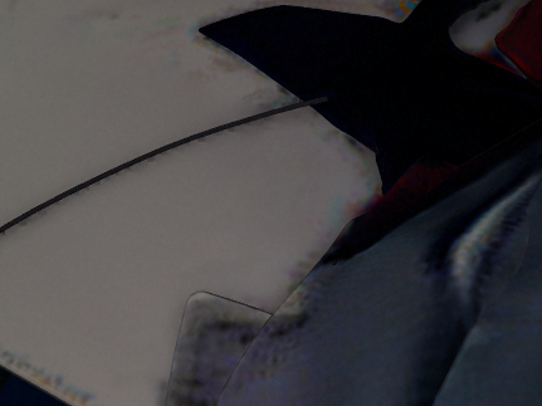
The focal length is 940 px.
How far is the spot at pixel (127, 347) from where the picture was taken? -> 36.0 centimetres.
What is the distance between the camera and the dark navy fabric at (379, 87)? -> 39.0 centimetres.
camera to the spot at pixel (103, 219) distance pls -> 38.3 centimetres.
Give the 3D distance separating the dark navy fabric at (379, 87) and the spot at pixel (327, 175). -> 4.5 centimetres.
